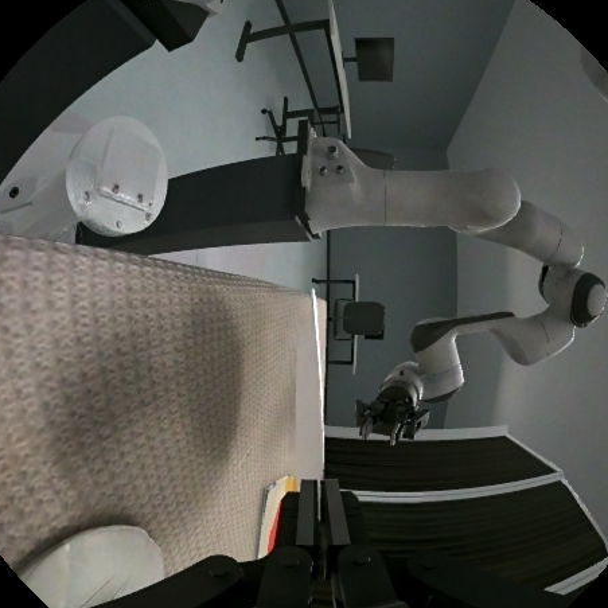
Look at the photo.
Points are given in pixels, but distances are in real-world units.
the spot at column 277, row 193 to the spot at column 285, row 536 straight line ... 19 inches
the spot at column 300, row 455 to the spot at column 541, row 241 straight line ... 22 inches
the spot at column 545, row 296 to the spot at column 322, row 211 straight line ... 23 inches
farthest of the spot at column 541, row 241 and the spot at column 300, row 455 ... the spot at column 541, row 241
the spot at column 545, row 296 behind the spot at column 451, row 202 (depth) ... 3 inches
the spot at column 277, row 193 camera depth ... 18 inches
